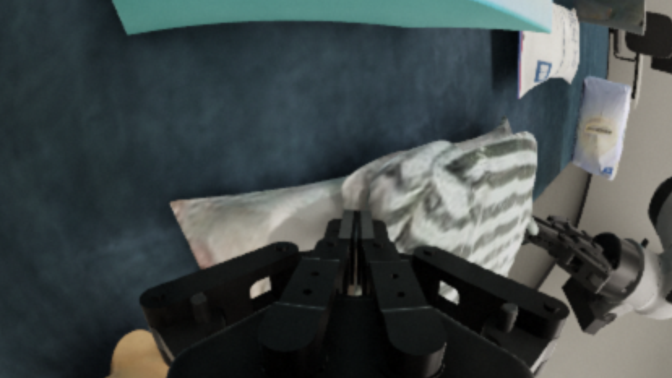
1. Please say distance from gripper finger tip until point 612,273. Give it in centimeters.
about 31.2 centimeters
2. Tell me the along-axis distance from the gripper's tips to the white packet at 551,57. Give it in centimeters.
about 12.6 centimeters
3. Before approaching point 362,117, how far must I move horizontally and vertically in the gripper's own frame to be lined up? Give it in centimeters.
right 0.3 centimeters and up 5.4 centimeters
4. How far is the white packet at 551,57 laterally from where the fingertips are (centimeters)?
right 18.5 centimeters
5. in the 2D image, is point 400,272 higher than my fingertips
no
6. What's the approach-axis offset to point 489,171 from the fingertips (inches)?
about 1.4 inches
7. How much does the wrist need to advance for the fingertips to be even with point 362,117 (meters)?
about 0.046 meters
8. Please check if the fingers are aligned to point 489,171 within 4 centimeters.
no
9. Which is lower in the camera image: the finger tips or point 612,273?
point 612,273
